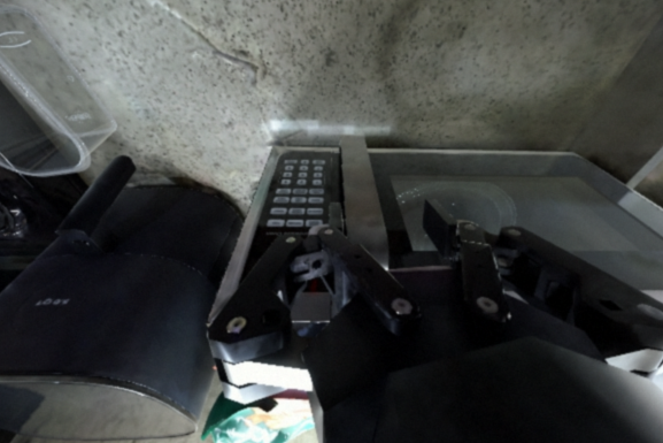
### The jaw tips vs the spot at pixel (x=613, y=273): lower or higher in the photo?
Higher.

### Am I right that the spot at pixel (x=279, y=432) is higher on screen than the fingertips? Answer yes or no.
No.

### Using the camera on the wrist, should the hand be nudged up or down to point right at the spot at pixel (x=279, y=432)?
Down.

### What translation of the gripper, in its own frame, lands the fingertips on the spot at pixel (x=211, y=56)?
Left by 19.0 cm, up by 12.6 cm and forward by 20.0 cm.

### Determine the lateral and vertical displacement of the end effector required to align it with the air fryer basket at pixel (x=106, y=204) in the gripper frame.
Left by 33.6 cm and down by 5.5 cm.

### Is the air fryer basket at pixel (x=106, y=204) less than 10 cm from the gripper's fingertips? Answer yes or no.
No.

